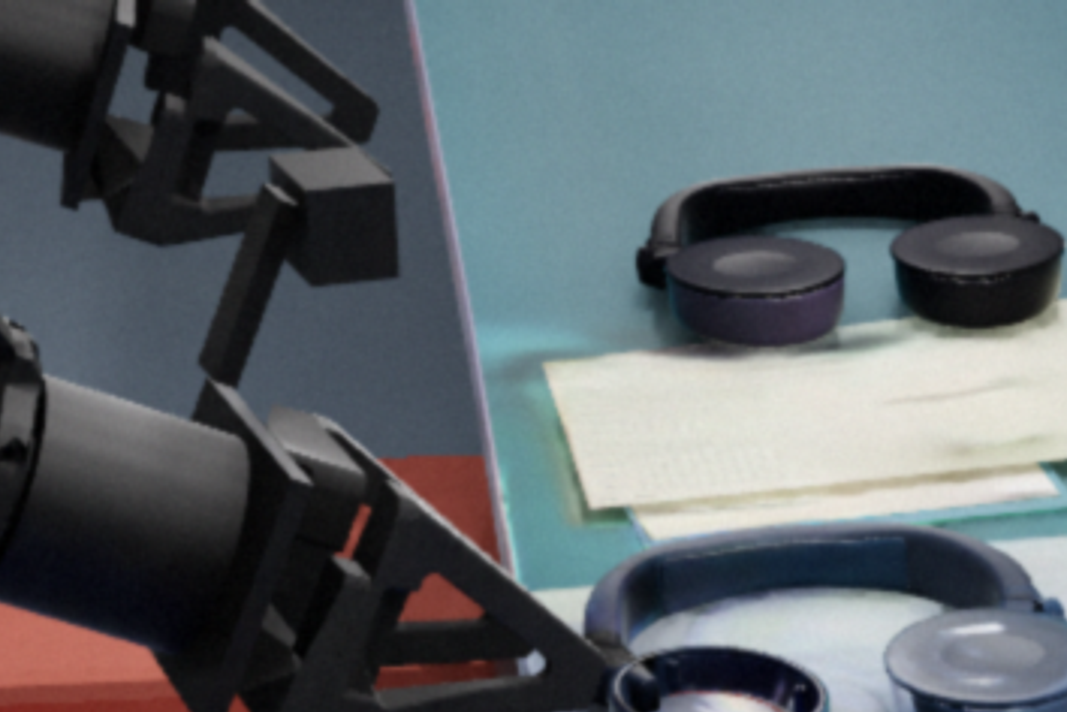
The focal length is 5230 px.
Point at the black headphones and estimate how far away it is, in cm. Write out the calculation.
Location: (1017, 270)
Edge pixels: (636, 271), (1060, 234)
Apparent size = √((1060 − 636)² + (271 − 234)²) = 426 px
Real size ≈ 16.9 cm
Distance = focal length × real size ÷ apparent size = 5230 × 16.9 ÷ 426 = 207.5 cm
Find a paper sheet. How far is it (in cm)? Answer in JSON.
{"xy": [806, 399], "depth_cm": 196.3}
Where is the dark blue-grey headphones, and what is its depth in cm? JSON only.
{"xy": [987, 662], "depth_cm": 165.7}
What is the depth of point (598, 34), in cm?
247.9
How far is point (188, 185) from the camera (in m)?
1.703
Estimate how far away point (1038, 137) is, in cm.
228.8
